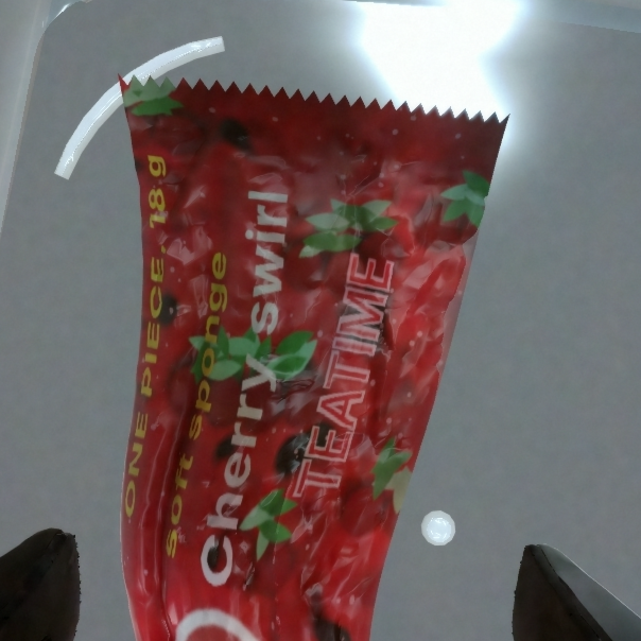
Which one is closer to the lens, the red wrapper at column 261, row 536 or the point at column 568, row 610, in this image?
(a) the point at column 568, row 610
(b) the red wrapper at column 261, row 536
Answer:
a
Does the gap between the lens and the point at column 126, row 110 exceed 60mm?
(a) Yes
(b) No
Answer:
a
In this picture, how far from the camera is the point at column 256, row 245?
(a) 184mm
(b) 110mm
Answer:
b
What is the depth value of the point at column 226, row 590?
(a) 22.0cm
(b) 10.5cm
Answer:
b
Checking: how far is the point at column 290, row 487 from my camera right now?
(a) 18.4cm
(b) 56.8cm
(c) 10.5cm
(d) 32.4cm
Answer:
c
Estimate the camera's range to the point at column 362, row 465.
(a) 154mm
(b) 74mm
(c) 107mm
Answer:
c
